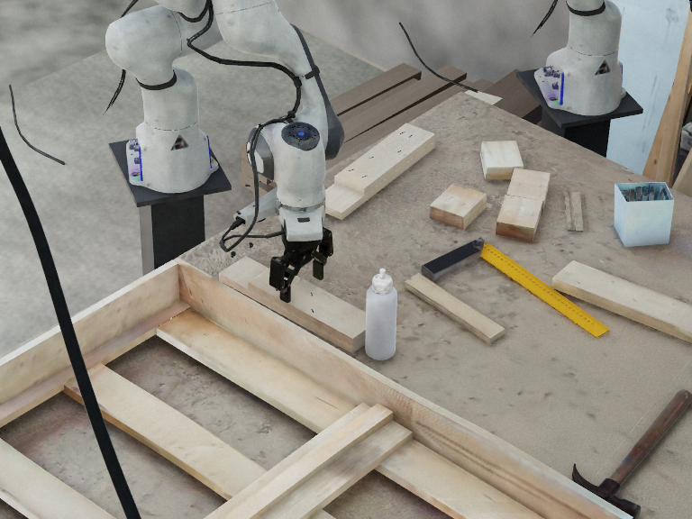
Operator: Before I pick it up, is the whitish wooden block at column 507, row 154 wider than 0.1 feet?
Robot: Yes
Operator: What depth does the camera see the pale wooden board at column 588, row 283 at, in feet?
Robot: 11.2 feet
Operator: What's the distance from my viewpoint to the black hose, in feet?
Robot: 8.8 feet
